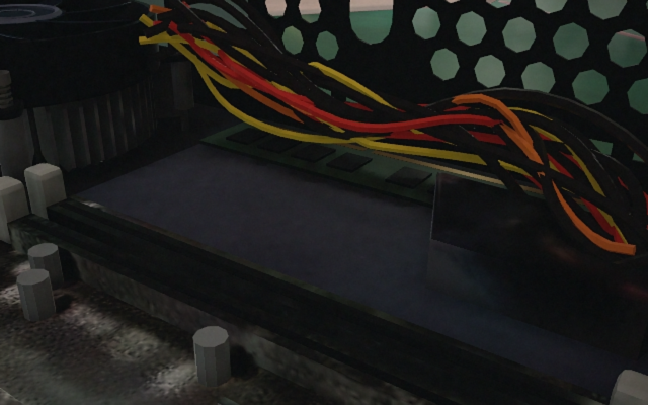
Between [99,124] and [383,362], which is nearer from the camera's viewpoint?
[383,362]

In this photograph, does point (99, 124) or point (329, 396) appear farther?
point (99, 124)

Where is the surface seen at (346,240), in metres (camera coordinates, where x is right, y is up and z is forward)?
(0.006, -0.010, 0.176)

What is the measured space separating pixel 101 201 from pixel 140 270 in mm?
60

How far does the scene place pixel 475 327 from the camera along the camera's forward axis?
0.14 metres

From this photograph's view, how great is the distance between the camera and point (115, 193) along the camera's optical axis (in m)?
0.20

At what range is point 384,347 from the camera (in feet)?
0.40

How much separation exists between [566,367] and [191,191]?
119mm

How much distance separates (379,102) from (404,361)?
80 millimetres

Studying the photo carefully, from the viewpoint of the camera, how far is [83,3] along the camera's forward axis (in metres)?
0.26

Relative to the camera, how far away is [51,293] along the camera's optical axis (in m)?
0.14

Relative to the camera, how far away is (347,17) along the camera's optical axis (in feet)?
0.74

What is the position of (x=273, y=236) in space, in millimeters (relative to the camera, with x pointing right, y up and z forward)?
(-13, -9, 177)

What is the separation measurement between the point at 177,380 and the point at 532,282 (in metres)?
0.07

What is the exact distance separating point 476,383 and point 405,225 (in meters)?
0.08

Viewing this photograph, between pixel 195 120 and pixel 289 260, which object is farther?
pixel 195 120

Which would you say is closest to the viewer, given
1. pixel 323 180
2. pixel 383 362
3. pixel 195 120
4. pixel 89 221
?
pixel 383 362

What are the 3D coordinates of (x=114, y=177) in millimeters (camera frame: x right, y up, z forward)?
(-67, 8, 211)

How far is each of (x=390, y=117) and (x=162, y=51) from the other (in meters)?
0.08

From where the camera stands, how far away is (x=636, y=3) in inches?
6.94

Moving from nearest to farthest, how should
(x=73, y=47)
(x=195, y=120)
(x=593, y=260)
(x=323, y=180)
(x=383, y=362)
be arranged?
(x=383, y=362)
(x=593, y=260)
(x=73, y=47)
(x=323, y=180)
(x=195, y=120)

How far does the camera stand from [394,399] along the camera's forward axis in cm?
10.9

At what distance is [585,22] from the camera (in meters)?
0.18
